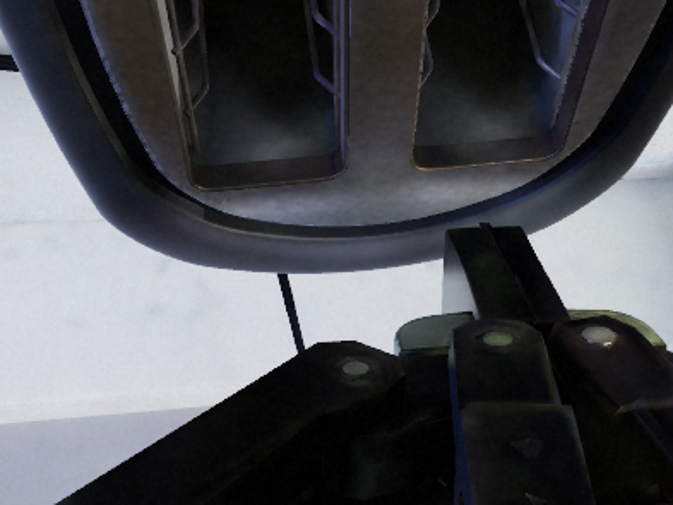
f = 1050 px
> what depth is the point at (492, 175) at
In millimeters, please.
254 millimetres
> How far does the camera sit from the point at (21, 307)? In millimeters, please.
543 millimetres
> Estimate the distance from the camera to the point at (137, 132). In millimeters, please.
226 millimetres
